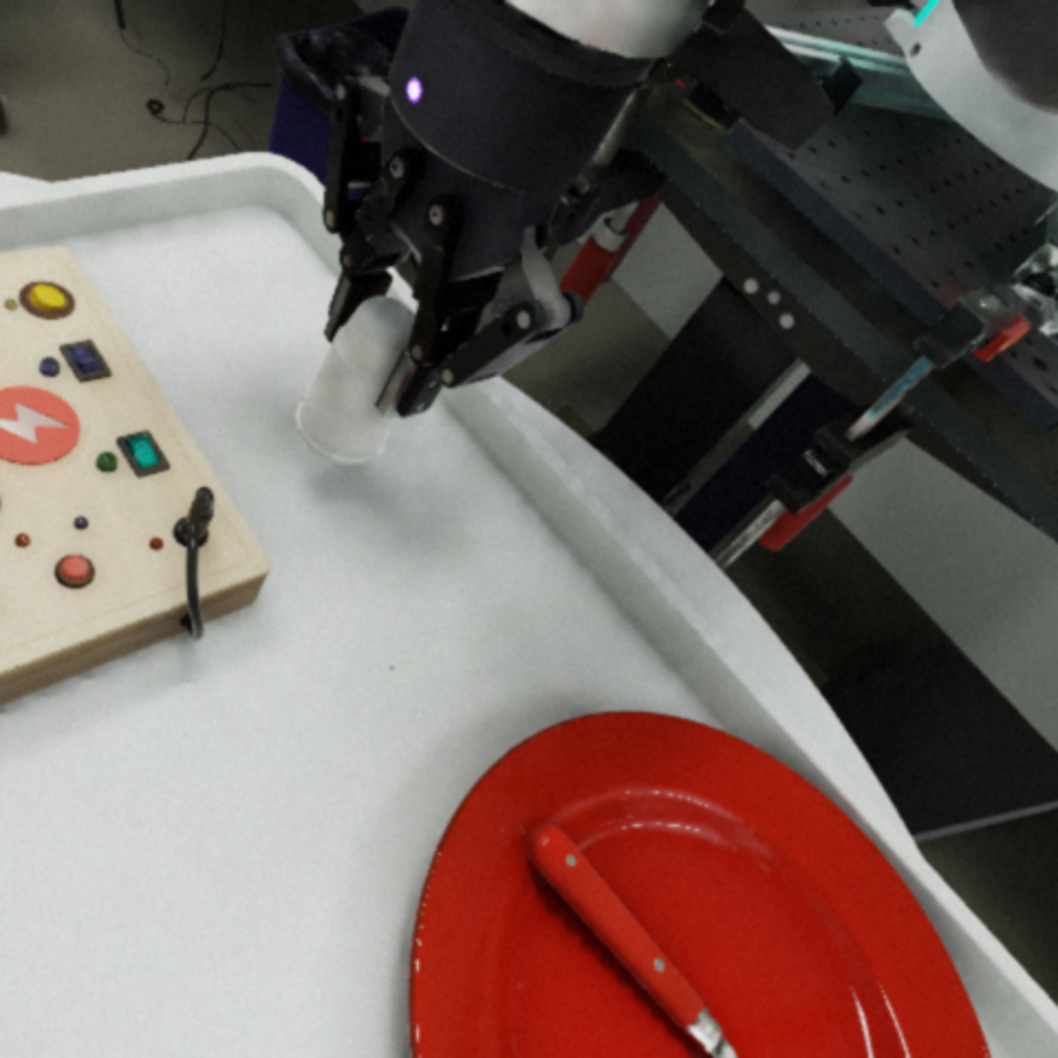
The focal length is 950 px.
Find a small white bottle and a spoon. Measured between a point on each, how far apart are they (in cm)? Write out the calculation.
Small white bottle: pixel (380, 327), depth ≈ 38.6 cm
Spoon: pixel (567, 867), depth ≈ 36.6 cm
Gap across the image ≈ 22.4 cm
Depth gap = 38.6 - 36.6 = 2.0 cm
Straight-line distance = sqrt(gap across the image^2 + depth gap^2) = sqrt(22.4^2 + 2.0^2) = 22.5 cm
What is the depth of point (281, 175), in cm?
55.3
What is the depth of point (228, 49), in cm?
202.7
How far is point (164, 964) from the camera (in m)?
0.32
